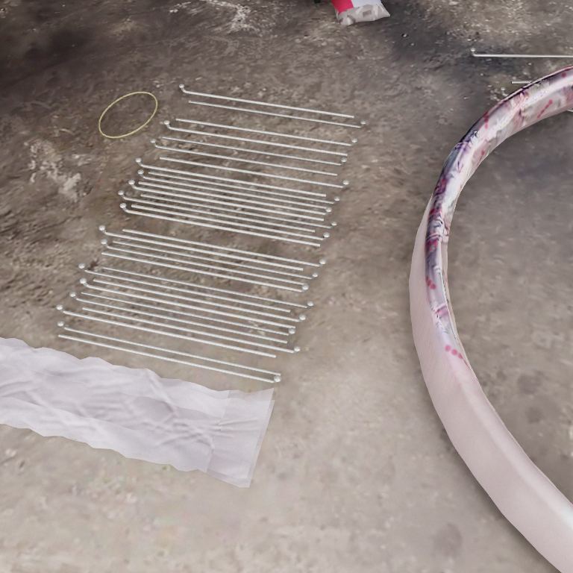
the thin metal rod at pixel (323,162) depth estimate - 563mm
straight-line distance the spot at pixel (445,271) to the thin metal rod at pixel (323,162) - 165mm
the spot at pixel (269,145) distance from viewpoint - 580mm
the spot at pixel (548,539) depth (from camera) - 360mm
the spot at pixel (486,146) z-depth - 512mm
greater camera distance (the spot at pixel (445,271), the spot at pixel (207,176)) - the spot at pixel (207,176)
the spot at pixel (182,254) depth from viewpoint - 514mm
